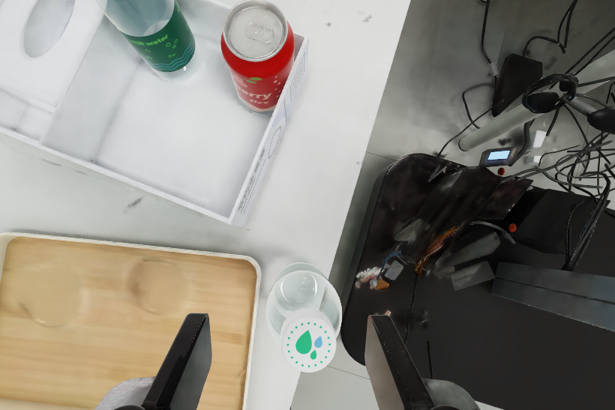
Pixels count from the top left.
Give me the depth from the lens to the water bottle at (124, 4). 9.9 inches.
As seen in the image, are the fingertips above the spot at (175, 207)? No.
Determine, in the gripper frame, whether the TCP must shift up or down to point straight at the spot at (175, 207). Down.
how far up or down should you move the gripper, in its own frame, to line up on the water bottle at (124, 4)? Up by 6.1 inches.
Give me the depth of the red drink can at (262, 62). 10.6 inches.
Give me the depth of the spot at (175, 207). 14.7 inches.
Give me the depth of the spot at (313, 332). 7.1 inches.
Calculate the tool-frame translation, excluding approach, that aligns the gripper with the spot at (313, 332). Right by 0.5 inches and down by 1.7 inches.
